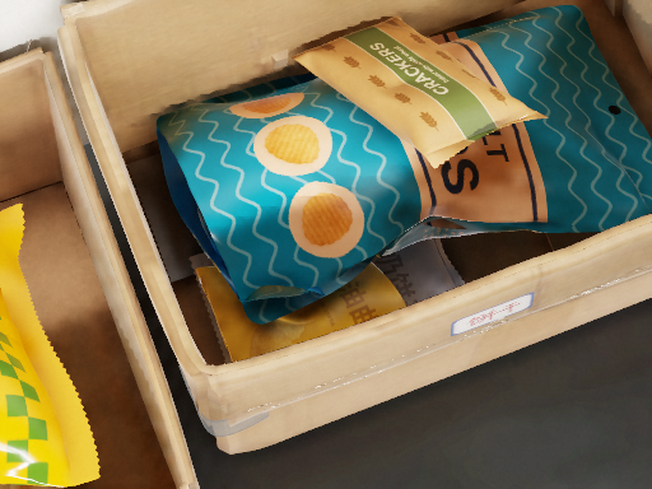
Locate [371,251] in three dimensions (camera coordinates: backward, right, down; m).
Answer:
(-1.022, 0.021, 0.003)

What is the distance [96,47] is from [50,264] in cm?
15.3

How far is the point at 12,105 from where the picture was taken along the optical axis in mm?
1017

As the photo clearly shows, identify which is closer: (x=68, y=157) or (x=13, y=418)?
(x=13, y=418)

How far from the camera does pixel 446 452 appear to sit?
3.543ft

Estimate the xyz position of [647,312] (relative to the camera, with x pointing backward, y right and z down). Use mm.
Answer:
(-1101, 160, 34)

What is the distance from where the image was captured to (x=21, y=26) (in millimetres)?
978

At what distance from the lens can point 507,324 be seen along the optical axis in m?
1.009

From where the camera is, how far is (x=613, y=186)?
1.050 m

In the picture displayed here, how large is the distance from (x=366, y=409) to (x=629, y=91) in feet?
0.697

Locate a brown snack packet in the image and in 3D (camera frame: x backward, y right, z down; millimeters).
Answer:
(399, 88), at (-1031, 34, -73)

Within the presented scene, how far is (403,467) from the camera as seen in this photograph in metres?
1.078

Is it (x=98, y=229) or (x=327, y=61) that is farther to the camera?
(x=327, y=61)

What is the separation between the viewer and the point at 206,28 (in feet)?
3.341

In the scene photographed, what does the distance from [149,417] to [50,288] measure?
8.3cm

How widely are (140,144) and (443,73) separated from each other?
6.87 inches

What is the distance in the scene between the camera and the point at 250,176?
3.371 feet
